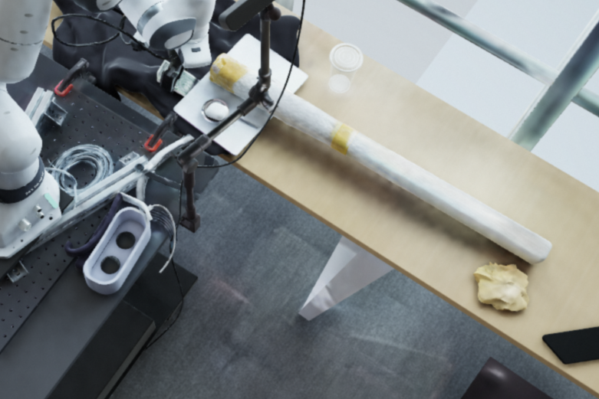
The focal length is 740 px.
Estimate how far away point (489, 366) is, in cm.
235.2
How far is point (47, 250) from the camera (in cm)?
162.5
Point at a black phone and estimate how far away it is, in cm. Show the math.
Position in the image: (580, 351)
Edges: (583, 328), (588, 360)
Size in pixels = sqrt((588 - 583)^2 + (360 - 328)^2) = 32 px
Real size: about 7.3 cm
Depth = focal length * real size / size in pixels = 740 * 7.3 / 32 = 168.8 cm
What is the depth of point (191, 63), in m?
1.64
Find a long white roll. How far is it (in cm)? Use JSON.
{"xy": [383, 160], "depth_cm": 172.3}
